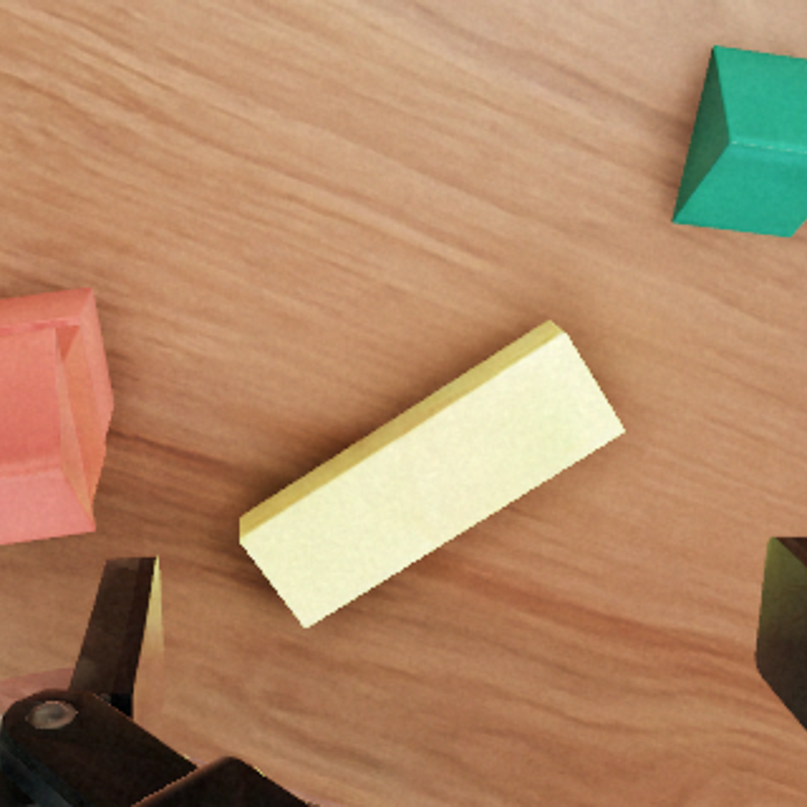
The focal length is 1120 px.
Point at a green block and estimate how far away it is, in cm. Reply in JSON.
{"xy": [752, 160], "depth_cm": 24.1}
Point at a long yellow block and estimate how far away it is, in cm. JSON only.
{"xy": [500, 455], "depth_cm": 26.3}
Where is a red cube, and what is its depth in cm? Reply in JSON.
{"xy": [84, 382], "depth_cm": 22.7}
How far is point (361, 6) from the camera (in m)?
0.246
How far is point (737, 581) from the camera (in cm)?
29.2
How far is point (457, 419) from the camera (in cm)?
26.0
